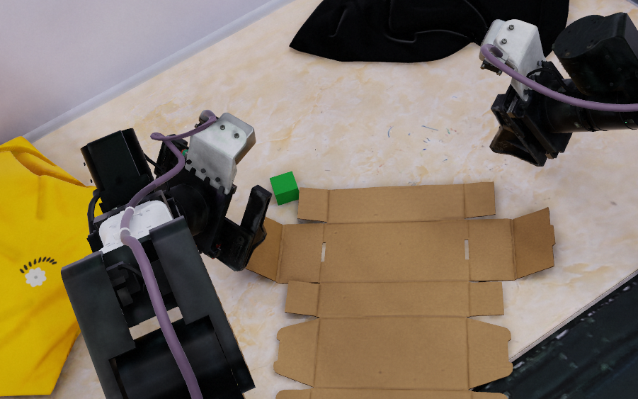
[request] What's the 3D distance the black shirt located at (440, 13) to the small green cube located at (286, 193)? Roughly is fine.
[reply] 36 cm
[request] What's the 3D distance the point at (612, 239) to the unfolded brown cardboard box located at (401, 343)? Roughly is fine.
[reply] 28 cm
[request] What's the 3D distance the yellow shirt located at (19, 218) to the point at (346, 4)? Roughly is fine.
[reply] 59 cm
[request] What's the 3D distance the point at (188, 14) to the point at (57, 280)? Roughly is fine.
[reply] 50 cm
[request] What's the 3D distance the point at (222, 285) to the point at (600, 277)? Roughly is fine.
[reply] 45 cm
